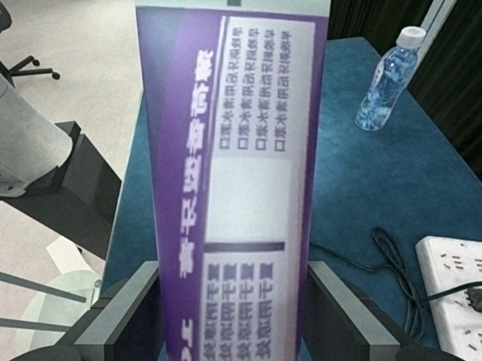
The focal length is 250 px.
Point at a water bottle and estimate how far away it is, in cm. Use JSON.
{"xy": [402, 59], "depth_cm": 36.8}
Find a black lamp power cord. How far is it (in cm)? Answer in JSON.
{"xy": [420, 309], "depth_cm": 29.7}
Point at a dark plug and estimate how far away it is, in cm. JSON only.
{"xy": [481, 305], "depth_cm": 27.1}
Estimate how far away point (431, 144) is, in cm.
45.2
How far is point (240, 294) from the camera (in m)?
0.06
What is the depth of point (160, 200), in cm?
6.4
